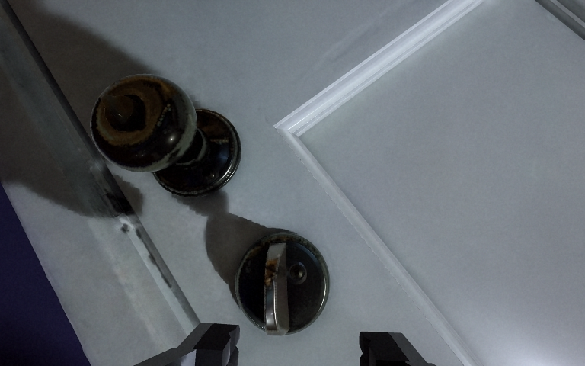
Using the gripper's own axes, the move from the fingertips to the point at (476, 104) is 15.2 cm to the right, 14.2 cm up and 8.1 cm forward.
The point at (474, 319) lies to the gripper's right.
The forward offset of the point at (474, 319) from the gripper's fingertips along the approach axis is 7.6 cm.
Relative to the jaws, the side-to-side position of the point at (30, 158) is 18.1 cm to the left.
The up/down move of the end effector in its own frame that lines it up with the point at (30, 158) is 8.6 cm up.
